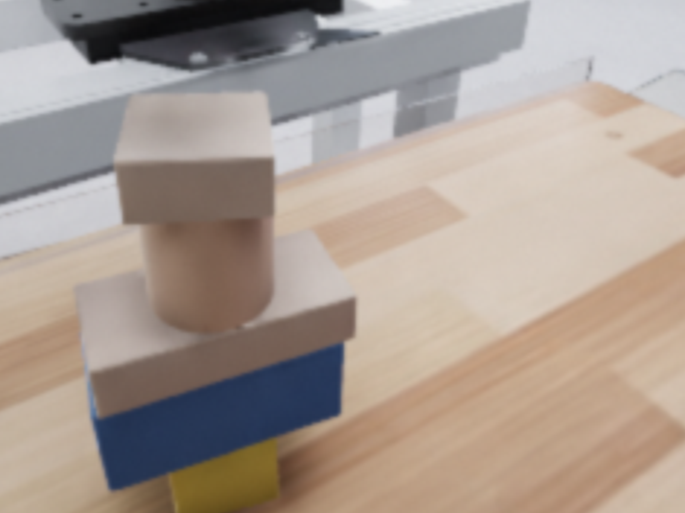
Jaw opening for the plain wooden cube (centimetres)? Format: JSON
Answer: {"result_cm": 2.8}
Is the plain wooden cube nearer to the camera than the blue block near (231, 403), or the other way round? Format: JSON
Answer: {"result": "plain wooden cube"}
Please tell me the depth of the plain wooden cylinder near (231, 284) as seen from the camera. Report lengths in centimetres. Format: JSON
Answer: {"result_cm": 13.5}
Length of the straight line joining the plain wooden cube near (199, 141) and the plain wooden flat block near (144, 348) (centimetres)? Format: JSON
Answer: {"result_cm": 4.6}
